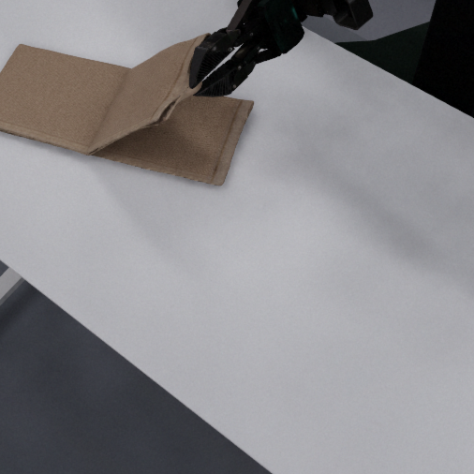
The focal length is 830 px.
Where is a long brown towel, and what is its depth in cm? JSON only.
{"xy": [38, 102], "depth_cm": 123.3}
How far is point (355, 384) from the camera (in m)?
0.998
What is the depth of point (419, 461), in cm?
94.7
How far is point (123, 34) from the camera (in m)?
1.328
